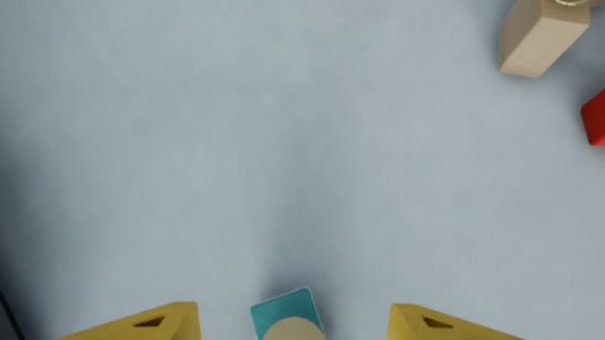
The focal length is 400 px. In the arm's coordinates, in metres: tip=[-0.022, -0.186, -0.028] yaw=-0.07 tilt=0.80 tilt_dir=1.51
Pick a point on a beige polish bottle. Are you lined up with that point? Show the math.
Beige polish bottle: at (535, 33)
Going straight down, the gripper lands at: (293, 319)
Offset right in the image ≈ 0.106 m
Offset up in the image ≈ 0.123 m
Image right, in the arm's axes = (cos(yaw), sin(yaw)) = (cos(-0.07), sin(-0.07)) = (0.998, -0.070)
Image up, in the arm's axes = (-sin(yaw), cos(yaw)) = (0.070, 0.998)
Move = offset right × image right + offset up × image up = 0.106 × (0.998, -0.070) + 0.123 × (0.070, 0.998) = (0.114, 0.115) m
Goal = tip + move = (-0.022, -0.186) + (0.114, 0.115) = (0.092, -0.071) m
Distance to move = √(0.114² + 0.115²) = 0.162 m
Lined up (within 0.02 m)? 0.162 ≥ 0.02, so no
